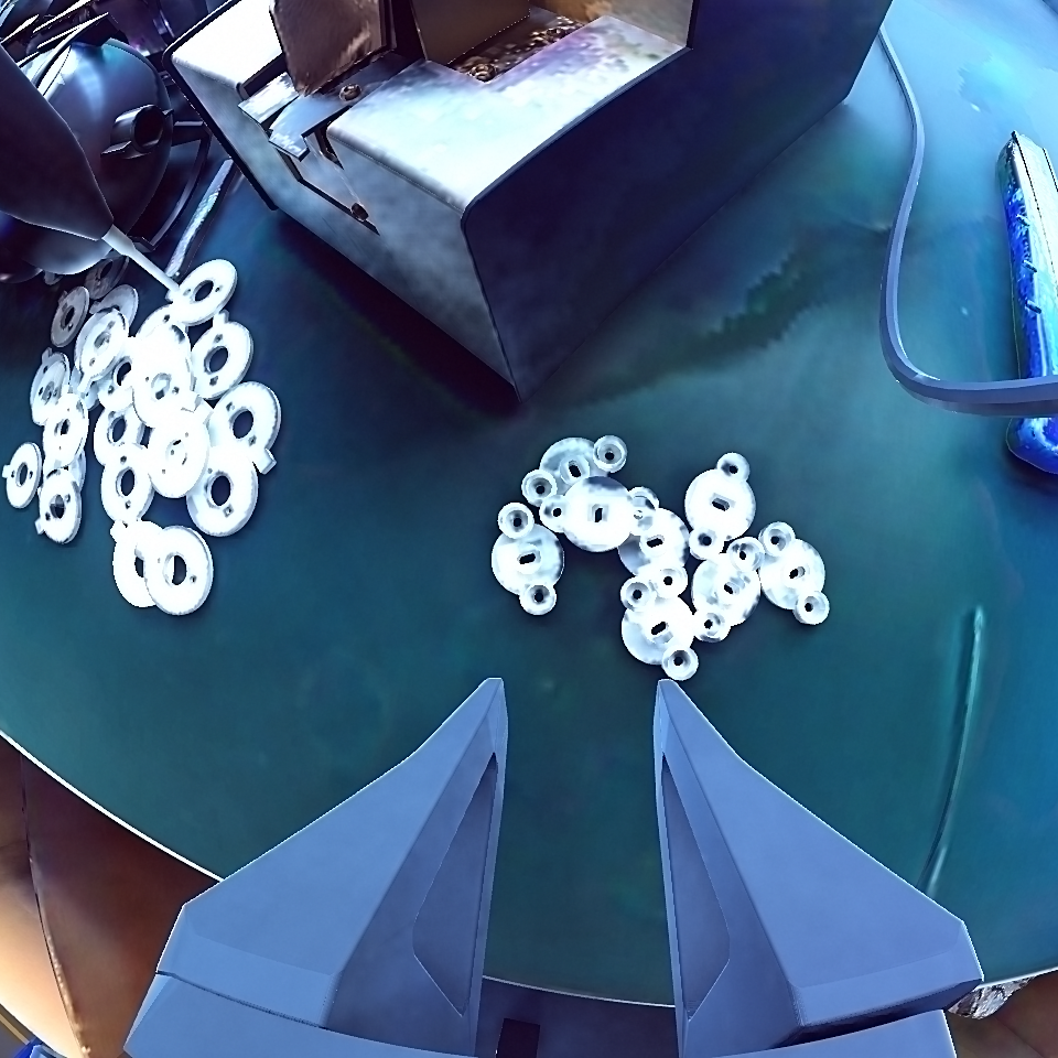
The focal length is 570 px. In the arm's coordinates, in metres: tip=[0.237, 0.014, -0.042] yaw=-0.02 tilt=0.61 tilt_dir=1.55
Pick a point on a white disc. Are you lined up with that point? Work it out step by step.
White disc: at (549, 569)
Where the gripper would land, going straight down: (582, 681)
Gap right in the image ≈ -0.009 m
Gap up in the image ≈ 0.028 m
Image right, in the arm's axes = (cos(yaw), sin(yaw)) = (cos(-0.02), sin(-0.02)) = (1.000, -0.020)
Image up, in the arm's axes = (-sin(yaw), cos(yaw)) = (0.020, 1.000)
Move = gap right · image right + gap up · image up = -0.009 · (1.000, -0.020) + 0.028 · (0.020, 1.000) = (-0.008, 0.028) m
Goal = tip + move = (0.237, 0.014) + (-0.008, 0.028) = (0.229, 0.042) m
Length of the move = √((-0.008)² + 0.028²) = 0.029 m
Lined up (within 0.02 m)? 0.029 ≥ 0.02, so no
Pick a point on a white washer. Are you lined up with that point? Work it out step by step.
White washer: at (135, 587)
Where the gripper would land, going straight down: (582, 681)
Gap right in the image ≈ -0.144 m
Gap up in the image ≈ 0.018 m
Image right, in the arm's axes = (cos(yaw), sin(yaw)) = (cos(-0.02), sin(-0.02)) = (1.000, -0.020)
Image up, in the arm's axes = (-sin(yaw), cos(yaw)) = (0.020, 1.000)
Move = gap right · image right + gap up · image up = -0.144 · (1.000, -0.020) + 0.018 · (0.020, 1.000) = (-0.144, 0.021) m
Goal = tip + move = (0.237, 0.014) + (-0.144, 0.021) = (0.093, 0.035) m
Length of the move = √((-0.144)² + 0.021²) = 0.146 m
Lined up (within 0.02 m)? 0.146 ≥ 0.02, so no
